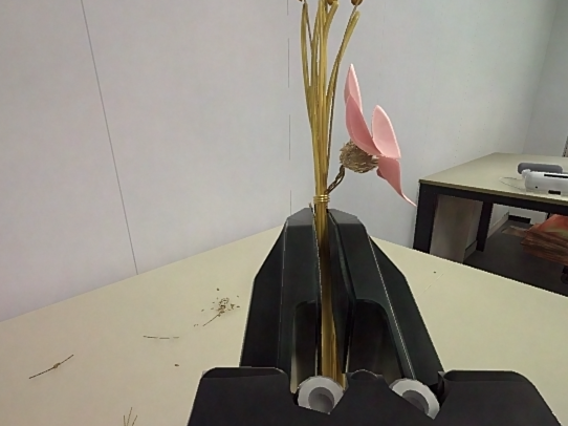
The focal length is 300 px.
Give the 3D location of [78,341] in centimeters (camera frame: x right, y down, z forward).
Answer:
(-27.6, 17.3, 40.3)

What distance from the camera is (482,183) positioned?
1.239 meters

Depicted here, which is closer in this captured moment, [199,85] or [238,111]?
[199,85]

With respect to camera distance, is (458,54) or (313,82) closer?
(313,82)

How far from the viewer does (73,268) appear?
0.500 m

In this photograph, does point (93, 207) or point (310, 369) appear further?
point (93, 207)

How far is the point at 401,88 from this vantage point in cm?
107.3

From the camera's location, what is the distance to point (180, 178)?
0.592m

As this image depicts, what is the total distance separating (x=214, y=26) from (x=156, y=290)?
494mm

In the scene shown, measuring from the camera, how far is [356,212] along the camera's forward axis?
1.052 meters

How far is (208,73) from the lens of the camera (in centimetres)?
58.3

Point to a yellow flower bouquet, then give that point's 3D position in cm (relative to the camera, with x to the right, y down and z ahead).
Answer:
(364,142), at (2.1, -1.8, 7.8)

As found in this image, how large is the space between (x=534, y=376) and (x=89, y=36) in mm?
732

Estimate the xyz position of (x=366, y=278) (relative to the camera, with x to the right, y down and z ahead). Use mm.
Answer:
(17, 13, 61)

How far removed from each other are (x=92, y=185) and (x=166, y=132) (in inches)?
6.00

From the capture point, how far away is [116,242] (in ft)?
1.763

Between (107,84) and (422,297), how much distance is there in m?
0.605

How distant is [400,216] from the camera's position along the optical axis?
1.300m
